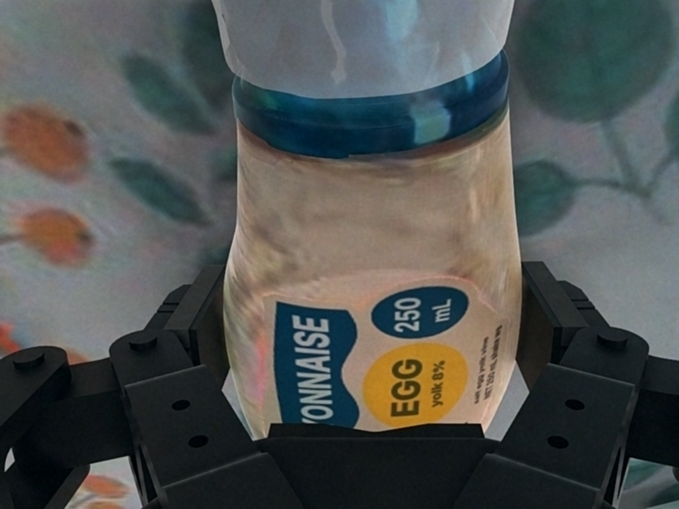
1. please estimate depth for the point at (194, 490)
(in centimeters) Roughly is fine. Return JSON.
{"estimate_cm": 7}
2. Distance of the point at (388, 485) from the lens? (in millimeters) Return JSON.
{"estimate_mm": 78}
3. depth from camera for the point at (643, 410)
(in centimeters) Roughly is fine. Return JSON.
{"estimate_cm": 10}
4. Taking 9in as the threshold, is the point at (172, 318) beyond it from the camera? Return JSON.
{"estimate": false}
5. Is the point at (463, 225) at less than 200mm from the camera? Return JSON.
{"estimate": true}
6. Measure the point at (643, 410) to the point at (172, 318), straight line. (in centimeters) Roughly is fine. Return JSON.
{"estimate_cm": 9}
